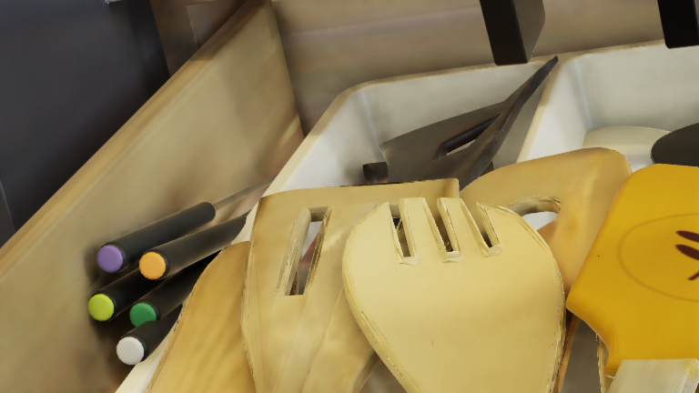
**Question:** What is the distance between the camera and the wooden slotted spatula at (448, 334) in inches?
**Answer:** 17.0 in.

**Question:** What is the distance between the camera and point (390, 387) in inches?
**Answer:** 19.2 in.

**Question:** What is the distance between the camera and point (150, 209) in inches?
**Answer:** 22.0 in.

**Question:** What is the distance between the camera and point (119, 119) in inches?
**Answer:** 24.6 in.

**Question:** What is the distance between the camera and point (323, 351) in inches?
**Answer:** 17.4 in.

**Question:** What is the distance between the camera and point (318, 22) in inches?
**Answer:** 27.7 in.

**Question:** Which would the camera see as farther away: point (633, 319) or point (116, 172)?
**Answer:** Point (116, 172).

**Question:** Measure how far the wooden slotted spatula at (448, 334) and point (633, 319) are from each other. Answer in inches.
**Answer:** 2.0 in.

